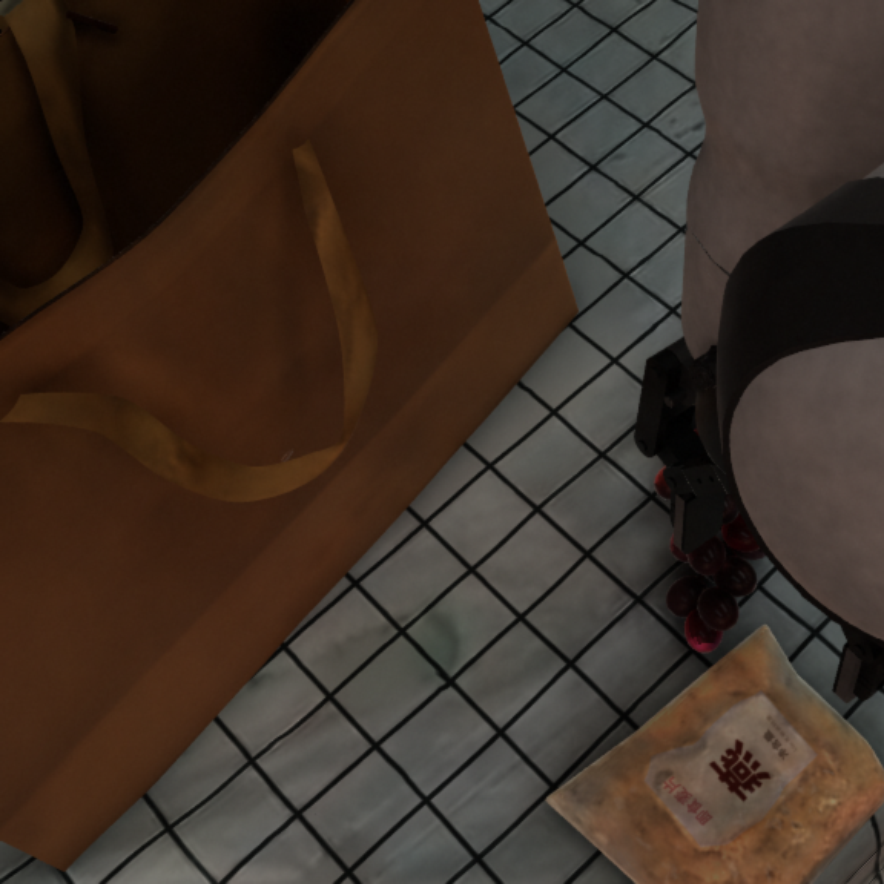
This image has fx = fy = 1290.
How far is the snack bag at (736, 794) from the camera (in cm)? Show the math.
Real size ≈ 12.1 cm
Endpoints: (631, 879), (838, 713)
Size in the image = √((838 − 631)² + (879 − 713)²) = 265 px
Depth = focal length × real size / size in the image = 1290 × 12.1 / 265 = 58.9 cm
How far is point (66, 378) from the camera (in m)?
0.48
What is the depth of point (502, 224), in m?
0.67
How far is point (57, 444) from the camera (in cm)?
49.2
